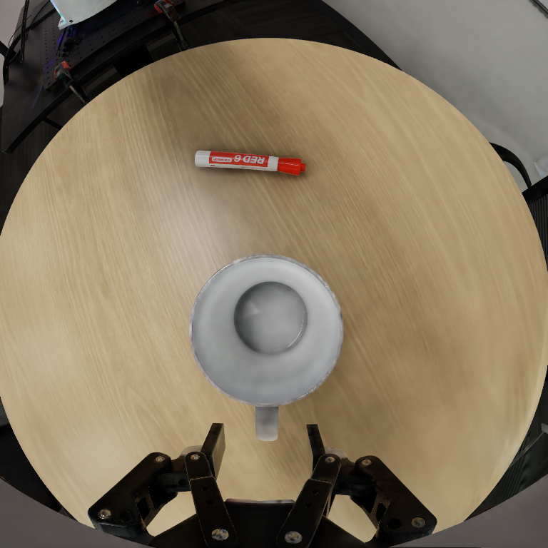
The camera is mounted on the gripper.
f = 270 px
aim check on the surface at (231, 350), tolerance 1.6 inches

nope

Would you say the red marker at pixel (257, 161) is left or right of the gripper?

That's left.

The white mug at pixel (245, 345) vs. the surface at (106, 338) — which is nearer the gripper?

The white mug at pixel (245, 345) is the closer one.

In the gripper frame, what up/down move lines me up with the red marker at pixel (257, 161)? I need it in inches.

The up/down move of the end effector in its own frame that lines it up with the red marker at pixel (257, 161) is 9 inches up.

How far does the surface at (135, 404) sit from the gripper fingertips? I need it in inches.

Something like 7 inches.

